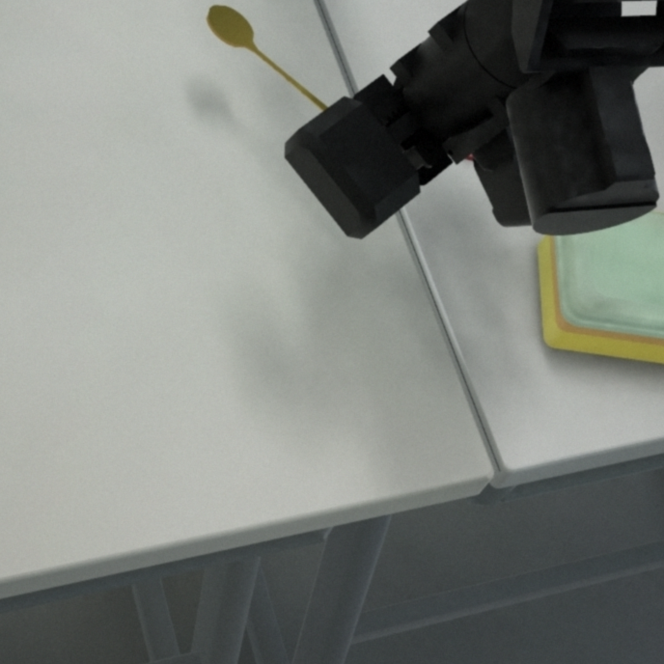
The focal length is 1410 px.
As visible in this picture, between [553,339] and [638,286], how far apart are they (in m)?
0.06

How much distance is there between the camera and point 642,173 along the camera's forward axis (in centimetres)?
59.1

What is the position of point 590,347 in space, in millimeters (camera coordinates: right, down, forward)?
(153, 9, 838)

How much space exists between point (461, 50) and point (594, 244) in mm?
204

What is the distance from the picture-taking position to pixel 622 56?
60.6 centimetres

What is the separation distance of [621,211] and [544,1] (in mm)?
107

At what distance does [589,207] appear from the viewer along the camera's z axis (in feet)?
2.02

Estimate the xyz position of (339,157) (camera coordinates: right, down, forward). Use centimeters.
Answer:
(0.4, -8.4, 67.8)

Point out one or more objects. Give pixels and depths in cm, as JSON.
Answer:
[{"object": "gold spoon", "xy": [233, 32], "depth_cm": 82.7}]

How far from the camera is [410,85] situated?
70.8 cm

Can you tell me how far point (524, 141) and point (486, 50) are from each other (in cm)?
5.6

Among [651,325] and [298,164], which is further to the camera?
[651,325]

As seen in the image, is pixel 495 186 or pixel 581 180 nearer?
pixel 581 180

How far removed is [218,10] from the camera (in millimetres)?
829

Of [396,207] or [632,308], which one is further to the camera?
[632,308]

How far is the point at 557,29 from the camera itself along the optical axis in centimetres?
59.2

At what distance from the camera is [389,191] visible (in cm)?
68.5

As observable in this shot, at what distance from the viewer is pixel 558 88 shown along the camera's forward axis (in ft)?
2.00
